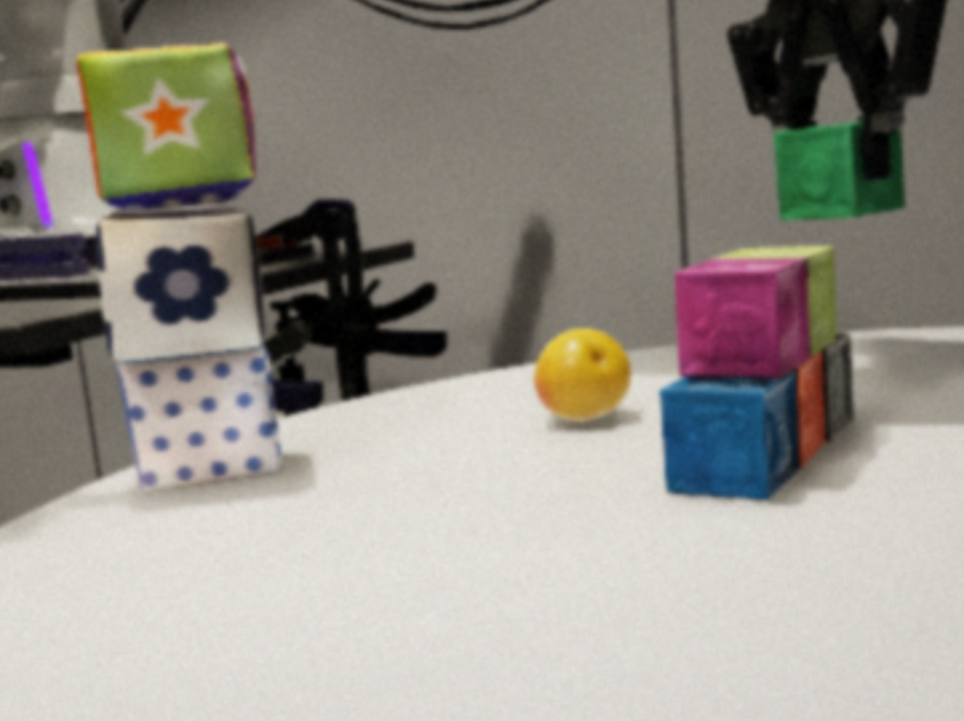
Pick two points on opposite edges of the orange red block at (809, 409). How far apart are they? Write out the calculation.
Real size ≈ 5.3 cm
Endpoints: (807, 361), (812, 456)
Size in the image = √((812 - 807)² + (456 - 361)²) = 95 px
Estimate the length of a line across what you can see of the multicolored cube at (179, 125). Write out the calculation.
Real size ≈ 8.4 cm
Endpoints: (88, 134), (253, 118)
Size in the image = √((253 - 88)² + (134 - 118)²) = 166 px
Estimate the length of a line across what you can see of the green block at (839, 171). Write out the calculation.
Real size ≈ 5.3 cm
Endpoints: (837, 125), (842, 218)
Size in the image = √((842 - 837)² + (218 - 125)²) = 93 px
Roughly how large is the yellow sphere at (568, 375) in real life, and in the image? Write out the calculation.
Real size ≈ 6.0 cm
Endpoints: (534, 375), (630, 375)
Size in the image = 630 - 534 = 96 px
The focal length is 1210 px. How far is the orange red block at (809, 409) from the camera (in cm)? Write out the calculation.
Distance = focal length · real size / size in the image = 1210 · 5.3 / 95 = 67.5 cm
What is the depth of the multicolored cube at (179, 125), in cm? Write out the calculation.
Distance = focal length · real size / size in the image = 1210 · 8.4 / 166 = 61.2 cm
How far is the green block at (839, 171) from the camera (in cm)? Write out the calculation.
Distance = focal length · real size / size in the image = 1210 · 5.3 / 93 = 69.0 cm
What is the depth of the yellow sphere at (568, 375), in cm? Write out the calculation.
Distance = focal length · real size / size in the image = 1210 · 6.0 / 96 = 75.6 cm
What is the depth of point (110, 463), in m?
2.402
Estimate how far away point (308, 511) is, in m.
0.625
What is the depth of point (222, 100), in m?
0.643
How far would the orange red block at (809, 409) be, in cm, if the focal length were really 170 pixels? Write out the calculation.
Distance = focal length · real size / size in the image = 170 · 5.3 / 95 = 9.5 cm
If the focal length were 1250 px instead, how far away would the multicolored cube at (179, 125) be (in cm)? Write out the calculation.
Distance = focal length · real size / size in the image = 1250 · 8.4 / 166 = 63.3 cm
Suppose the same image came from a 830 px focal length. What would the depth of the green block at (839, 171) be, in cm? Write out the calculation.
Distance = focal length · real size / size in the image = 830 · 5.3 / 93 = 47.3 cm
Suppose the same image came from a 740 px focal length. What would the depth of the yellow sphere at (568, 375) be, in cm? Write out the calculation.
Distance = focal length · real size / size in the image = 740 · 6.0 / 96 = 46.2 cm
